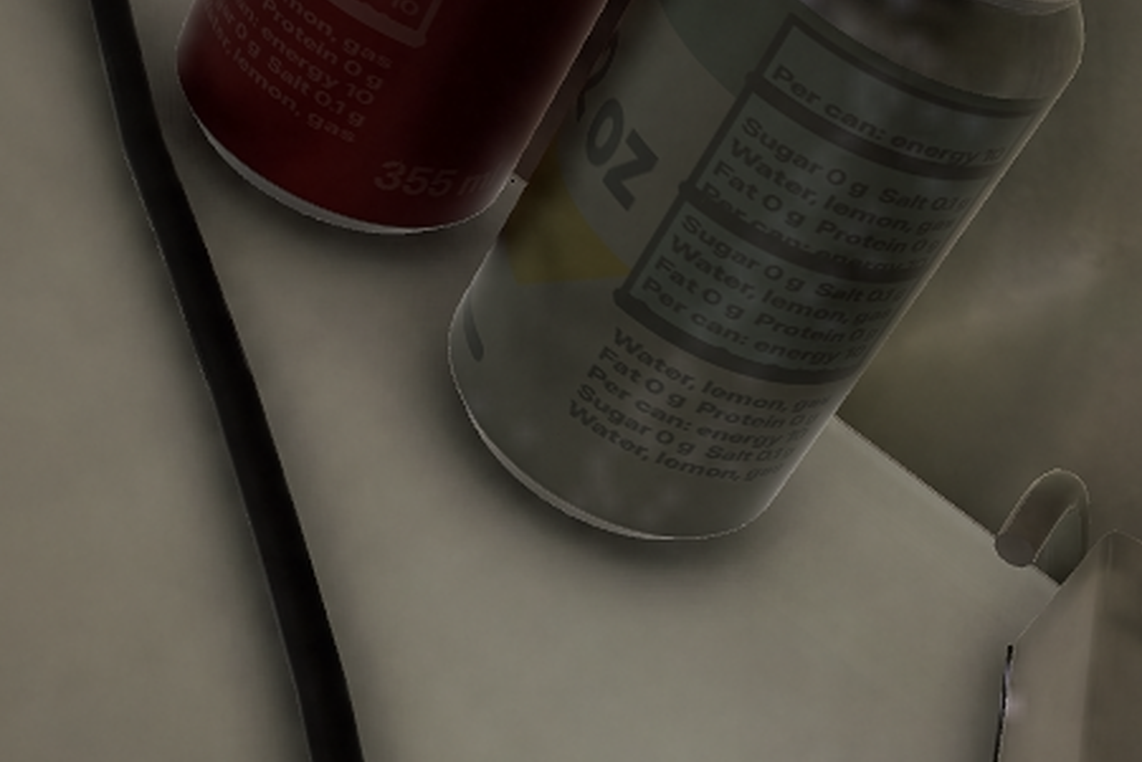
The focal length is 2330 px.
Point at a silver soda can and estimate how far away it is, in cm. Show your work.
Pixel: (662, 272)
Edge pixels: (599, 55), (931, 277)
Size in the image = √((931 - 599)² + (277 - 55)²) = 399 px
True size ≈ 6.3 cm
Depth = focal length · true size / size in the image = 2330 · 6.3 / 399 = 36.8 cm
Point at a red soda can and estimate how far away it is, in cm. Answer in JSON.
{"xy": [416, 46], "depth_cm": 39.6}
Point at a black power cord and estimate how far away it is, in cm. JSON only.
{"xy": [165, 203], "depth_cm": 39.6}
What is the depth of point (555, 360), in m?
0.380
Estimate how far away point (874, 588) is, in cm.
42.8
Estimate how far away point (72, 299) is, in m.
0.378
